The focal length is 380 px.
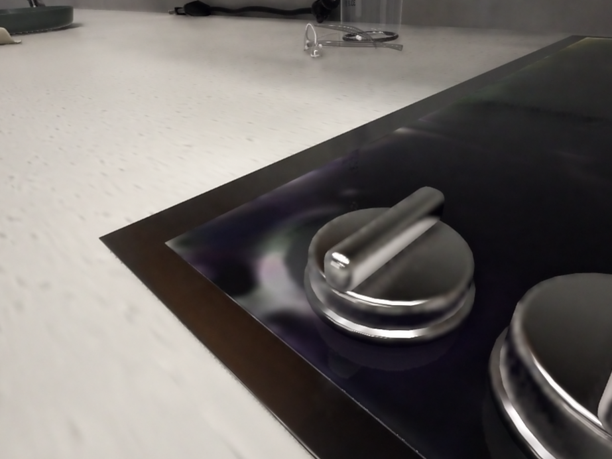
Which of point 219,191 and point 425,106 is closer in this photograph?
point 219,191

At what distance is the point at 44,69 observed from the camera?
428 millimetres

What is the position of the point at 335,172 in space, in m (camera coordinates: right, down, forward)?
(0.012, -0.024, 0.159)

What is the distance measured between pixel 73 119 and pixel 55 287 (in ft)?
0.628

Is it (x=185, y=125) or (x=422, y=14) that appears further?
(x=422, y=14)

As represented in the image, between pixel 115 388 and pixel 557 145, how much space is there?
0.625 feet

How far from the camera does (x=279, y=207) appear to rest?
138 millimetres

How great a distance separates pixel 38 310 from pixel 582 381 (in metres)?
0.128

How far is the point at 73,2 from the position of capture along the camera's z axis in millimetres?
1506

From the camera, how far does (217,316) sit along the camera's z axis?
0.096 metres

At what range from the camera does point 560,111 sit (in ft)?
0.679

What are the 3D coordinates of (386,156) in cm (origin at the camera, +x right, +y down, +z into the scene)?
(3.6, -3.3, 17.0)

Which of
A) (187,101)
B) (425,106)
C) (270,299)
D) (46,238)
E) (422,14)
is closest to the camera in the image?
(270,299)

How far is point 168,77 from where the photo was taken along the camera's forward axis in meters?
0.356

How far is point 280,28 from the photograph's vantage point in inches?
24.69

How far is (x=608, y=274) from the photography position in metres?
0.076

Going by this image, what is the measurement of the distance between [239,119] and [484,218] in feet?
0.550
